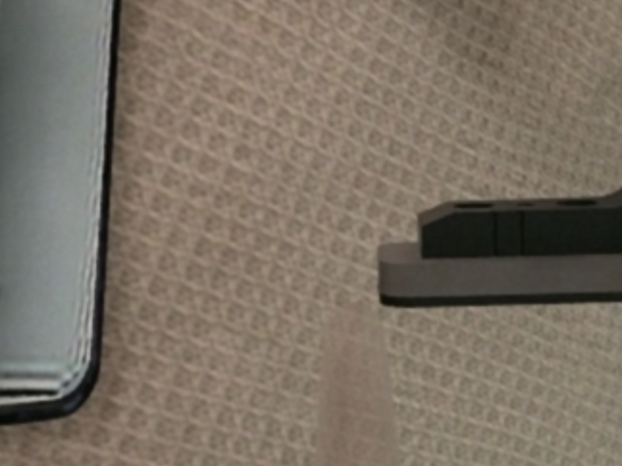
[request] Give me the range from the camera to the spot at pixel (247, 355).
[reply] around 464 millimeters
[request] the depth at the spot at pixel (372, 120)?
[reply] around 501 millimeters
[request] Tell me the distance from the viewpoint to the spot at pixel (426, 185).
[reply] around 526 millimeters
